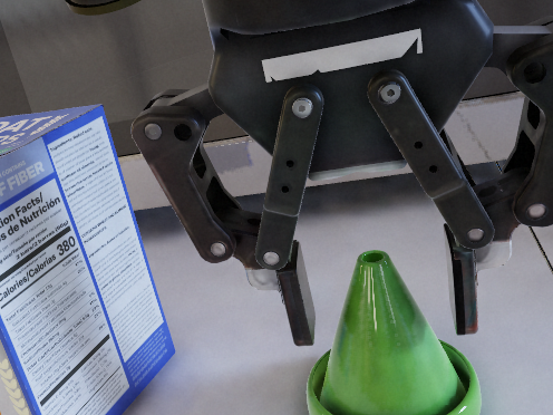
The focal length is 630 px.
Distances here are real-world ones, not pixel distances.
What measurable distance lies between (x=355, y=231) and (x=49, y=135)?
233 mm

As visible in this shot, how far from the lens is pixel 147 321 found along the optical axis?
1.006ft

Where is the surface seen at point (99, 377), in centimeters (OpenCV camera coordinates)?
(-8.0, 7.7, 27.4)

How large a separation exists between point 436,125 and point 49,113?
7.16 inches

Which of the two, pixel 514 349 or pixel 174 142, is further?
pixel 514 349

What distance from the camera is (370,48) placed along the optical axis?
184 millimetres

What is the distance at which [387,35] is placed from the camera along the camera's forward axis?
0.182 meters

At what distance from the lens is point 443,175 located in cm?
19.6

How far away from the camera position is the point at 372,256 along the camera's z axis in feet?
0.810

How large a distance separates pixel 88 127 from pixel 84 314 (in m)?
0.082

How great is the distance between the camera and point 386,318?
0.780 ft

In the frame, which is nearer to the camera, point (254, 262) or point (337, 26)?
point (337, 26)

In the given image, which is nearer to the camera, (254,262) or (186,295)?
(254,262)

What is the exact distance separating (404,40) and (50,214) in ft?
0.504

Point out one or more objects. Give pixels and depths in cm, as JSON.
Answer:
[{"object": "blue cardboard box", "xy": [18, 257], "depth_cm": 23.3}, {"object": "green funnel", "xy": [401, 375], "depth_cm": 23.9}]

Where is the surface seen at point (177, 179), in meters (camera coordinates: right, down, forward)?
(-0.033, -0.010, 0.209)

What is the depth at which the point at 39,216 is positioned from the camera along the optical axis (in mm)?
245

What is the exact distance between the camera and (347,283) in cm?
36.6
